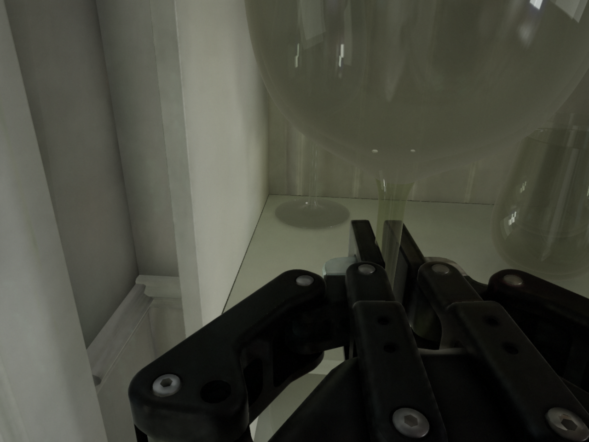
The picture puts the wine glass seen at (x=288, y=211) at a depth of 47 cm.
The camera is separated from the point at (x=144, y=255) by 61 cm.
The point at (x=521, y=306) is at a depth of 11 cm.
